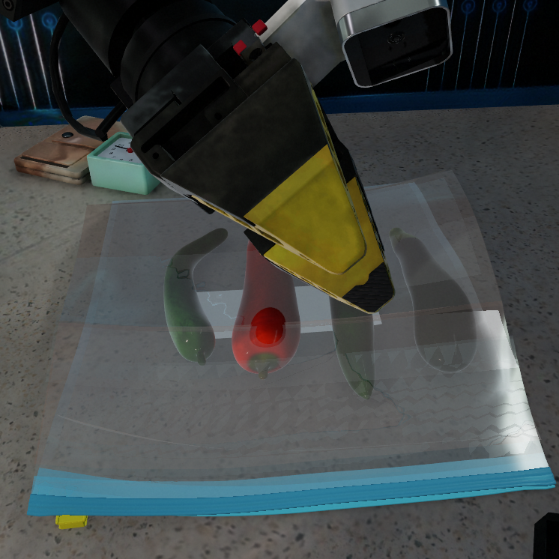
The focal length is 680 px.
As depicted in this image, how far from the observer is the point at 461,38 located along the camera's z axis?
0.809 meters

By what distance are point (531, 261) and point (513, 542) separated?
25.7cm

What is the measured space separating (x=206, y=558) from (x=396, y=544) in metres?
0.093

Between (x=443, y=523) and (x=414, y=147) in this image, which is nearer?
(x=443, y=523)

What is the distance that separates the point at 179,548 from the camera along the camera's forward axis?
0.330 m

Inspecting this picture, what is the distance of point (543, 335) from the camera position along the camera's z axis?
1.500 ft

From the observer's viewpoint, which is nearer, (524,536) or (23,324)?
(524,536)

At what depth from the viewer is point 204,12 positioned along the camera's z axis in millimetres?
295

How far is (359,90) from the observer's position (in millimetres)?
833

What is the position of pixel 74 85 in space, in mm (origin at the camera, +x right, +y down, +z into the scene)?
(-235, -222, 795)

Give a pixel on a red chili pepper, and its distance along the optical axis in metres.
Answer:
[267,333], 0.405 metres

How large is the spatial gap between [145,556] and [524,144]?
0.558 metres

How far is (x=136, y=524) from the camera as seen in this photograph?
0.340 m

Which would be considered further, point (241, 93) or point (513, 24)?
point (513, 24)

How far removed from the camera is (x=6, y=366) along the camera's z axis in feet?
1.430

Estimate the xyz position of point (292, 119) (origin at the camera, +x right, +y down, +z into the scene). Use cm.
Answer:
(0.4, -5.2, 22.4)

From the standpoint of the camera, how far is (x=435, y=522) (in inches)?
13.39
